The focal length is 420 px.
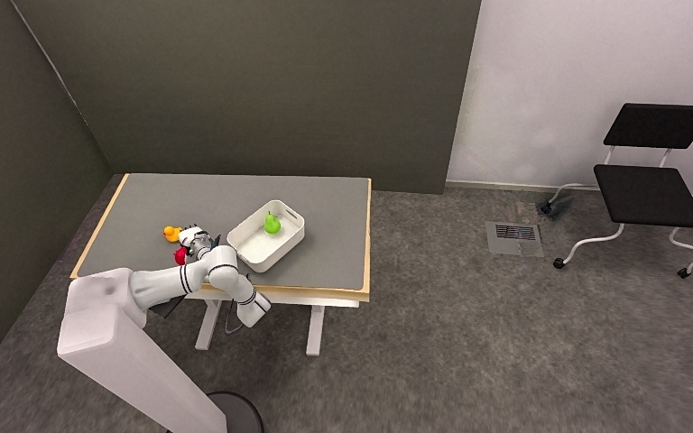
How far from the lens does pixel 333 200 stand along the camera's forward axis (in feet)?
6.322

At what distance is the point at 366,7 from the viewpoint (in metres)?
2.024

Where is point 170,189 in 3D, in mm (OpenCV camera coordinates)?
(-848, -129, 2015)

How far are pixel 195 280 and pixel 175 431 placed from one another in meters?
0.756

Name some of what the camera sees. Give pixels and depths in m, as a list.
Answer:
- white box (258, 245): 1.776 m

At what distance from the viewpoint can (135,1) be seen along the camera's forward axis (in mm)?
2146

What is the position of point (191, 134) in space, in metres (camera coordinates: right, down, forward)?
(-1.044, -0.551, 2.815)

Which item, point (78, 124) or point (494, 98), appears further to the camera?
point (78, 124)

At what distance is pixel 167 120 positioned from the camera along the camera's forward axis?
108.02 inches

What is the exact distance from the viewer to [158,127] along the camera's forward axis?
2803 mm

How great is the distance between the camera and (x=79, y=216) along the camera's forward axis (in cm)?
290.5

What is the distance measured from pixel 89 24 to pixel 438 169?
7.228 ft

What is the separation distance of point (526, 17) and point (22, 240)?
3.046 meters

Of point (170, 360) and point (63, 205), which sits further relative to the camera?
point (63, 205)

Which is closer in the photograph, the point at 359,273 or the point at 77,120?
the point at 359,273

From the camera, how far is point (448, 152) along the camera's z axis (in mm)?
2655

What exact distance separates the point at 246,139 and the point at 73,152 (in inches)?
46.29

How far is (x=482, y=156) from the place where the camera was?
2.765 m
